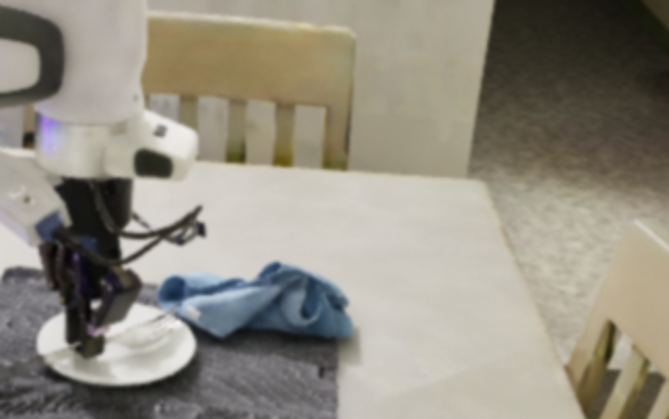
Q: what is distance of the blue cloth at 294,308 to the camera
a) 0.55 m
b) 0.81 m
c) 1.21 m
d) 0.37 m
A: c) 1.21 m
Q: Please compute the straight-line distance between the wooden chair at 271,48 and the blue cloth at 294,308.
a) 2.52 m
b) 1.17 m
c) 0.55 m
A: c) 0.55 m
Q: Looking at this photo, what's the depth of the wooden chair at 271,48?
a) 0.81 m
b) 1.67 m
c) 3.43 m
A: b) 1.67 m
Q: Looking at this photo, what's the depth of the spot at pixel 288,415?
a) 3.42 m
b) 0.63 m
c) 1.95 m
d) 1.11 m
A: d) 1.11 m
